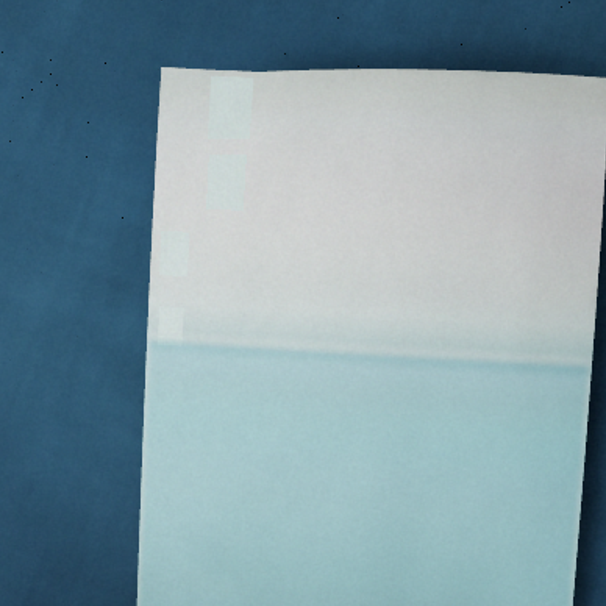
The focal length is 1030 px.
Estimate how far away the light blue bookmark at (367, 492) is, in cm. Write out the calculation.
True span: about 6.8 cm
Opposite edges: (142, 481), (580, 503)
Span in pixels = sqrt((580 - 142)^2 + (503 - 481)^2) = 439 px
Distance from the camera = focal length * true span / span in pixels = 1030 * 6.8 / 439 = 16.0 cm
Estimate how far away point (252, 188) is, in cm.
15.7
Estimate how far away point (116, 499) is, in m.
0.164
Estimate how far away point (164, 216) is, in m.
0.159
